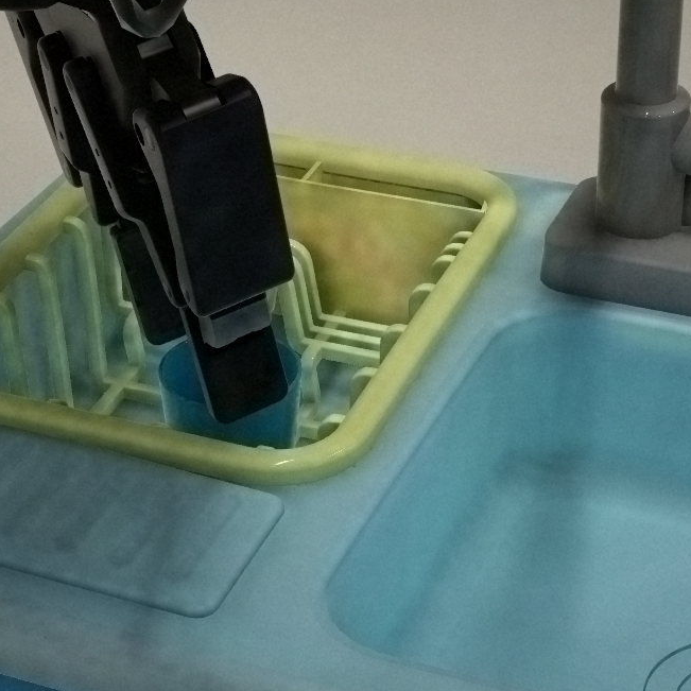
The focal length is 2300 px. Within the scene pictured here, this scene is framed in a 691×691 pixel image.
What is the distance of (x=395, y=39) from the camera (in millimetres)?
1080

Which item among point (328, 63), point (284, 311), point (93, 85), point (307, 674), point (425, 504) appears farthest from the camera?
point (328, 63)

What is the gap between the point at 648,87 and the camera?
0.66 metres

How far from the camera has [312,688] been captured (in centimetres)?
53.0

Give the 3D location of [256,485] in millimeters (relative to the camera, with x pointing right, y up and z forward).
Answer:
(-23, -36, 599)

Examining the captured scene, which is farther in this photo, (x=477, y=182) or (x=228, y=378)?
(x=477, y=182)

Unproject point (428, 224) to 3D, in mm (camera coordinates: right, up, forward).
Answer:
(26, 38, 720)

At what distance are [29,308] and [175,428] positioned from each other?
94 millimetres

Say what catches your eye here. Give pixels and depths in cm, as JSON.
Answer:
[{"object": "yellow dish rack", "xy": [383, 300], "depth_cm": 73.7}]

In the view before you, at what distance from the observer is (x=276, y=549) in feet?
1.89

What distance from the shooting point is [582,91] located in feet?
3.37

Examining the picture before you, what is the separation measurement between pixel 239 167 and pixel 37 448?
10.9 centimetres

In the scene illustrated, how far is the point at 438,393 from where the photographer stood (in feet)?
2.09

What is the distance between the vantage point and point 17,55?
1.07m

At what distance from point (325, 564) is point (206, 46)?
1.795 ft

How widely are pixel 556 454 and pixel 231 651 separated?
0.19m

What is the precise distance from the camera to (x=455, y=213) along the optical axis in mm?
715

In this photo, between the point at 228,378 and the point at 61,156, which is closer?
the point at 228,378
